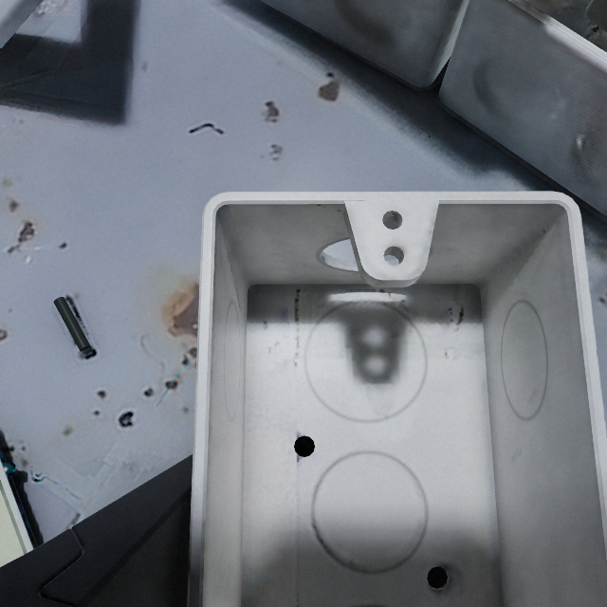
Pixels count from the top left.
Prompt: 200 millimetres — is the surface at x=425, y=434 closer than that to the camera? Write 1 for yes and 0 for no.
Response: 1

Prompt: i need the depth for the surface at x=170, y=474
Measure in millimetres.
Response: 94 millimetres

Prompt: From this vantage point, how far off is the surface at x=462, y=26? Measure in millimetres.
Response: 139 millimetres

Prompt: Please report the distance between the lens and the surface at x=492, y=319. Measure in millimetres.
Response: 128 millimetres

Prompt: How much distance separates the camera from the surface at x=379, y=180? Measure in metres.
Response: 0.167 metres

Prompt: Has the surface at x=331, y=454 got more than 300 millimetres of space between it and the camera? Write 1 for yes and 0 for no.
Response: 0

